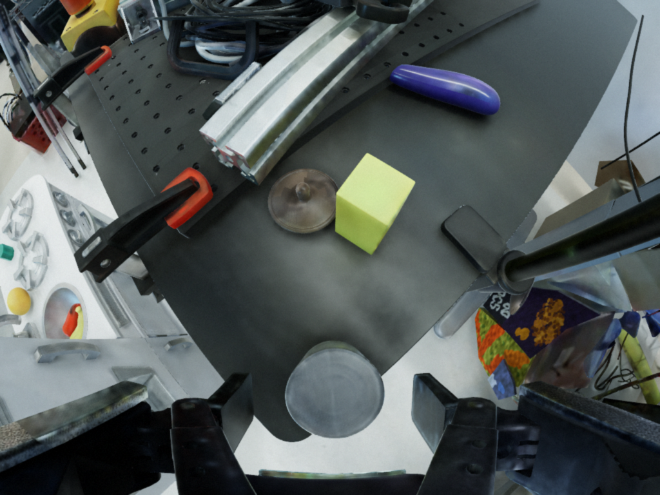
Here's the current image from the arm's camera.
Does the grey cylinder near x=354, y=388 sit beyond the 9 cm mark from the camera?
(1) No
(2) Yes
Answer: 2
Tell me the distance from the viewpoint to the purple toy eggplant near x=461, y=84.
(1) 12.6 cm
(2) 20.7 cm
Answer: 2
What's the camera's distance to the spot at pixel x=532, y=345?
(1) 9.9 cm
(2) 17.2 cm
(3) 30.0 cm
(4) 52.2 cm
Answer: 4
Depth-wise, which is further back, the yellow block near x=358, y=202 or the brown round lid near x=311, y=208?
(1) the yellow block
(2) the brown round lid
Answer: 2
